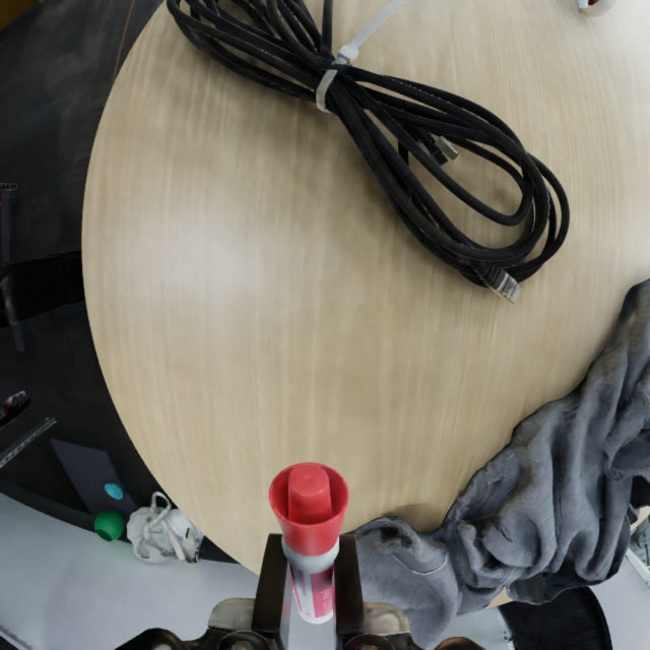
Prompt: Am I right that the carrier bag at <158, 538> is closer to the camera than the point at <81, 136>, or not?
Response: Nope.

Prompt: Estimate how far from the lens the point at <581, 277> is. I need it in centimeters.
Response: 17.7

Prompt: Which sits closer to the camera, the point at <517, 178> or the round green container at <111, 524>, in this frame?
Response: point at <517, 178>

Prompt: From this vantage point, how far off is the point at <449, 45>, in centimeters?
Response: 13.6

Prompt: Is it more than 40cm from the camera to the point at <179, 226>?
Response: Nope.

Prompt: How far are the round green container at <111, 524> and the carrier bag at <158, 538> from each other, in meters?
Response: 0.268

